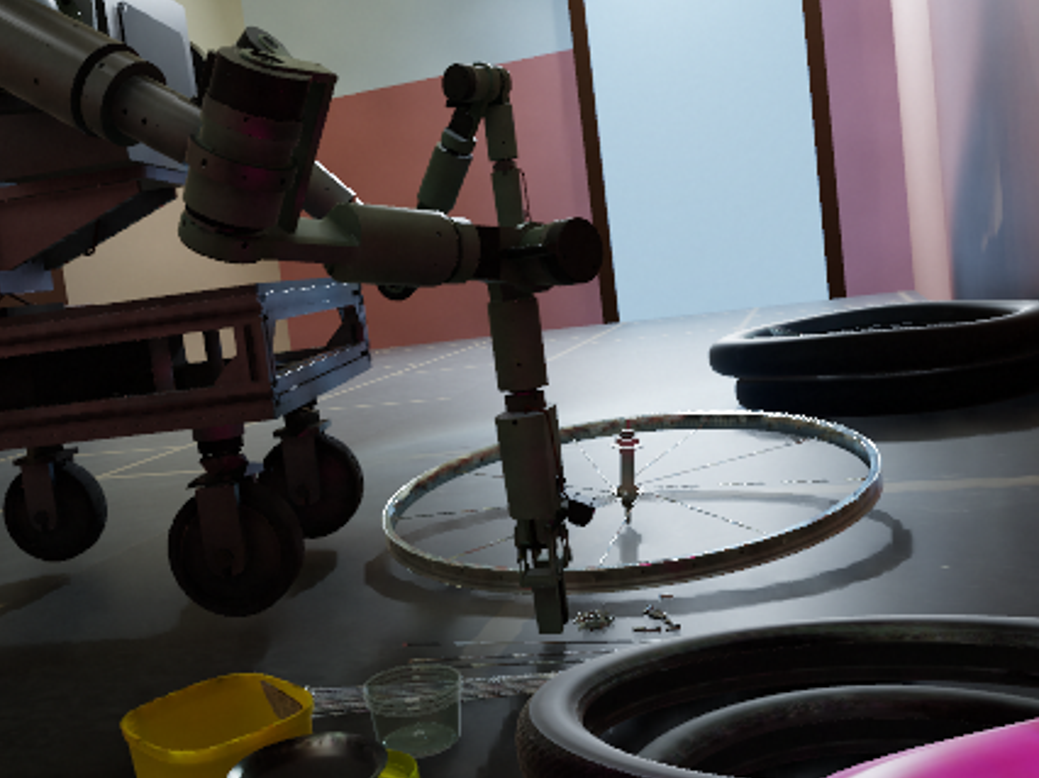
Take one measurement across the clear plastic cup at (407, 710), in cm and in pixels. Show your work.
True size ≈ 6.9 cm
Edges: (370, 710), (460, 710)
Size in pixels = 460 - 370 = 90 px
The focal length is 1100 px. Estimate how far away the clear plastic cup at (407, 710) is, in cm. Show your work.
Depth = focal length · true size / size in pixels = 1100 · 6.9 / 90 = 84.3 cm
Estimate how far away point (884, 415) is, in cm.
199.3
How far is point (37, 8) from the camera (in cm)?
84.4
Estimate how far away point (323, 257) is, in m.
0.824
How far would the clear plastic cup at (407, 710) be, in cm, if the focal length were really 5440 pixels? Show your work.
Depth = focal length · true size / size in pixels = 5440 · 6.9 / 90 = 417.1 cm
